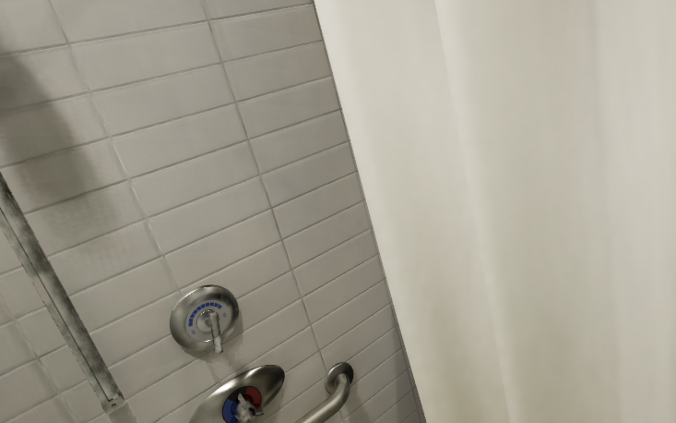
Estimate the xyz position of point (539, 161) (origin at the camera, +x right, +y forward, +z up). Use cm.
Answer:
(20.7, 41.1, 5.2)

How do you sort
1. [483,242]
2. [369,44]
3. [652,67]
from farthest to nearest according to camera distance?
[369,44], [483,242], [652,67]

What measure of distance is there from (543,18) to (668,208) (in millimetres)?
196

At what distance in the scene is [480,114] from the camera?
0.397 m

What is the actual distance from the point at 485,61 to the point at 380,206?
0.816 feet

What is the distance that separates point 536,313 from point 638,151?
23.7 cm

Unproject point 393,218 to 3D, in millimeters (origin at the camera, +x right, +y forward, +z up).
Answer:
(82, 580, -9)

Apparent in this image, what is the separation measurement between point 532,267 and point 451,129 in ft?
0.666

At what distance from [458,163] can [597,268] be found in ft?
0.687

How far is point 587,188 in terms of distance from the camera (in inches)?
16.26

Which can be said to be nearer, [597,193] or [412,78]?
[597,193]

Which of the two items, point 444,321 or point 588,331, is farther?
point 444,321

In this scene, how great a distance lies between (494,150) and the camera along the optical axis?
40.8cm

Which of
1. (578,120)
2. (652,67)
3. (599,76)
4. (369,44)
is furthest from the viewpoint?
(369,44)

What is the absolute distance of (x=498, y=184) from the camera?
42.1 centimetres

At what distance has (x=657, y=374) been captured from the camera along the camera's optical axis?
13.81 inches

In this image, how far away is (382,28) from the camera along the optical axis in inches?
19.85

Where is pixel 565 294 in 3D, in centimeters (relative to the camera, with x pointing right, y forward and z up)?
(26.6, 46.8, -9.5)

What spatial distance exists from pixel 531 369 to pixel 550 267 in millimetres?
142

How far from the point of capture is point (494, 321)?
1.623ft

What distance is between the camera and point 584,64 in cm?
36.6

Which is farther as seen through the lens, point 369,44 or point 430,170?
point 430,170

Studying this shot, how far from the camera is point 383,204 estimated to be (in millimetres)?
573
